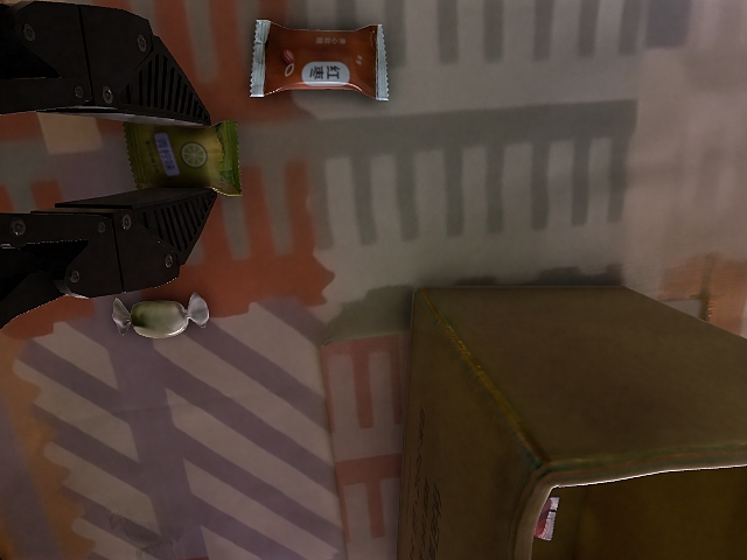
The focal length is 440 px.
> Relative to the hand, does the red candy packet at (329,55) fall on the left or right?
Easy: right.
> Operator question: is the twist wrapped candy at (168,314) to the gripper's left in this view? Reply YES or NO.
YES
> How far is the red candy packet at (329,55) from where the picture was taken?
That's 203 mm.
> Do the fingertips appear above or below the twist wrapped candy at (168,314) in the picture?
The fingertips appear above the twist wrapped candy at (168,314) in the picture.
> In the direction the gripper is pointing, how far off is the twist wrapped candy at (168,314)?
About 17 mm.
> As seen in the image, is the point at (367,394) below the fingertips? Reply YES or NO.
YES.
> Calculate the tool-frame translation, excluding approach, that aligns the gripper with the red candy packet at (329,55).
Shift 62 mm to the right and 44 mm up.
